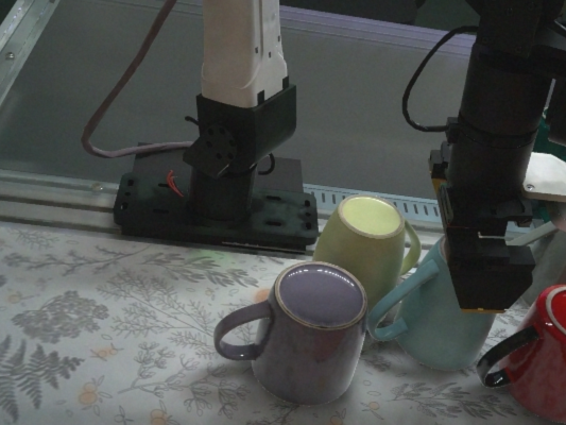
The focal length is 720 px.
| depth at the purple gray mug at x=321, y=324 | 53.9cm |
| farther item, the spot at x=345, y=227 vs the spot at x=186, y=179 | the spot at x=186, y=179 |
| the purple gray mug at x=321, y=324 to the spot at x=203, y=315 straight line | 14.2cm |
